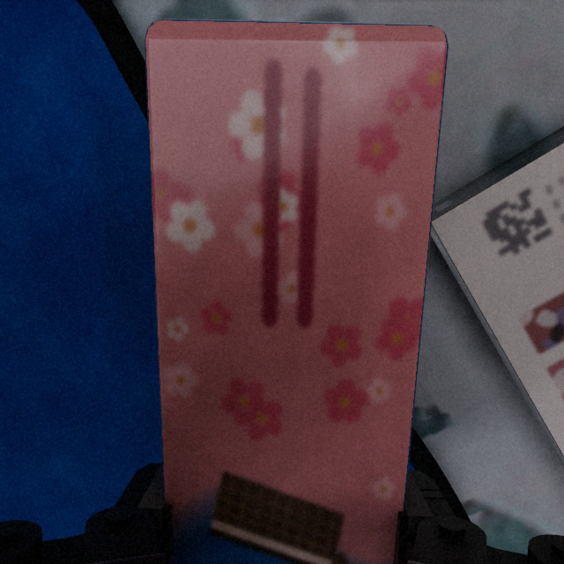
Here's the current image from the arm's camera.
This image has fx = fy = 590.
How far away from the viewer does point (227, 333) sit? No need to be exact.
11 centimeters
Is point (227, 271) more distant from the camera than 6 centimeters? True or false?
true
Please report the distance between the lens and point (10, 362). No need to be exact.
20 centimeters
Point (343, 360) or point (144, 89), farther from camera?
point (144, 89)
